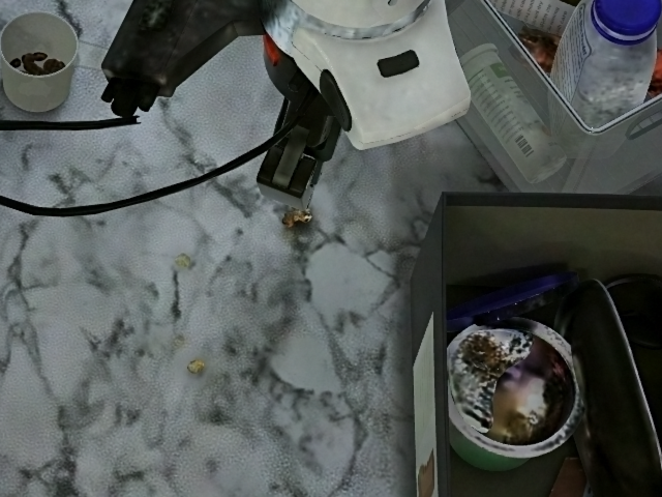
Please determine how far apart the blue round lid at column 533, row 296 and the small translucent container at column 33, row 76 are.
Around 0.33 meters.

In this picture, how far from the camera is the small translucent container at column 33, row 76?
I'd estimate 1.40 meters.

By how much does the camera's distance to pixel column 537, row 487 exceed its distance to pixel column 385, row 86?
Just about 0.19 meters.

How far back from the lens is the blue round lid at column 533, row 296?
I'd estimate 1.33 meters.

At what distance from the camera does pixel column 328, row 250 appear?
Somewhere near 1.42 meters.

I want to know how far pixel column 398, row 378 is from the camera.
It's about 1.39 meters away.

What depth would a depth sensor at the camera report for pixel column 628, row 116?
I'd estimate 1.34 meters.

